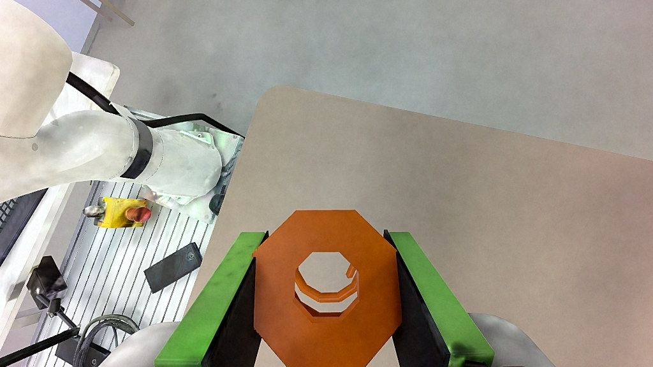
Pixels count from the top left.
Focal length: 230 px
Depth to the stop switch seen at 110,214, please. 53.1 centimeters
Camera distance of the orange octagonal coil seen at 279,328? 5.3 centimeters
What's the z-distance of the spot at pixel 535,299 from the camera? 28.5 centimeters
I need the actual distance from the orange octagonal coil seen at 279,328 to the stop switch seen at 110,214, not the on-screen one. 68.9 centimeters
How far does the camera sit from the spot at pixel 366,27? 137.5 centimeters
